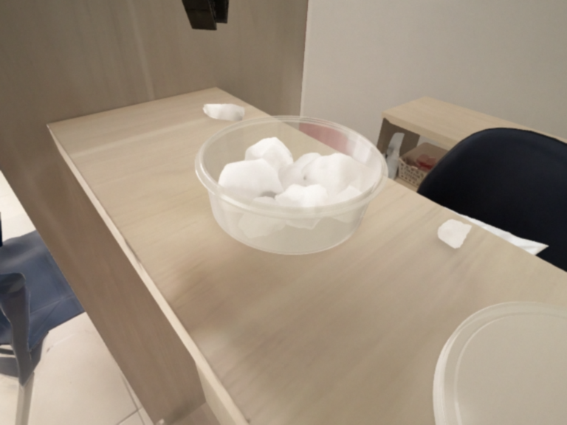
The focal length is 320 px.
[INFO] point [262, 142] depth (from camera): 0.31 m
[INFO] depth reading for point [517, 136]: 0.73 m
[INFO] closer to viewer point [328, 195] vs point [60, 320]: point [328, 195]
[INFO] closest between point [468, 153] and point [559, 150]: point [559, 150]
